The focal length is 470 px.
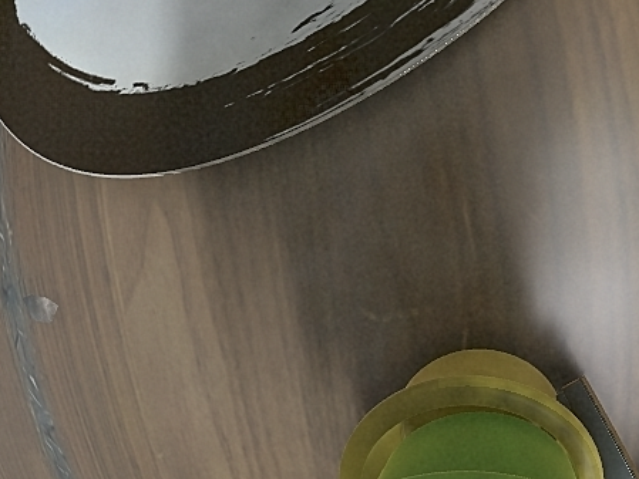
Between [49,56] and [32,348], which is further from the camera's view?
[32,348]

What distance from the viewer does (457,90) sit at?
0.349 ft

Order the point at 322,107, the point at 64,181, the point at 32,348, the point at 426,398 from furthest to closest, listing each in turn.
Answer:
the point at 32,348
the point at 64,181
the point at 322,107
the point at 426,398

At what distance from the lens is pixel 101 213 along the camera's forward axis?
153mm

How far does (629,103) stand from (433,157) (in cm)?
5.1

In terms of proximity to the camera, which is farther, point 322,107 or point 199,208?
point 199,208

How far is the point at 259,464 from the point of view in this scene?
141 mm

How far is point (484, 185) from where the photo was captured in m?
0.106

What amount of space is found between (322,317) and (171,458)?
3.45 inches

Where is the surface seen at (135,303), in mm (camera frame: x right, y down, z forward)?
(-63, 21, 151)

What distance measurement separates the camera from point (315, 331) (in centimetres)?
12.7

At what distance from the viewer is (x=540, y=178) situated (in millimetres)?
101

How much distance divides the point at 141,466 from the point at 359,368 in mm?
107

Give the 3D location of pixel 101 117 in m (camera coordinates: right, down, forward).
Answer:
(-0.069, -0.039, 0.134)

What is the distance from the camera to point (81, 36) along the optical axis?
0.472 feet

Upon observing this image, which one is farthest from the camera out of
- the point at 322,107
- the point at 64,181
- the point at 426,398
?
the point at 64,181

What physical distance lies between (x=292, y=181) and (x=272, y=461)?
0.289 feet

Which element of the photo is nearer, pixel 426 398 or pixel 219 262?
pixel 426 398

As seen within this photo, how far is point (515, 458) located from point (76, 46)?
6.97 inches

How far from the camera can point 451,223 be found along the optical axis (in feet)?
0.362

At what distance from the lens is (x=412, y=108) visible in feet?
0.364

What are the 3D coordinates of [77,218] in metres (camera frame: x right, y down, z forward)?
(-0.090, -0.009, 0.158)

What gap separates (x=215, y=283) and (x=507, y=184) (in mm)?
86
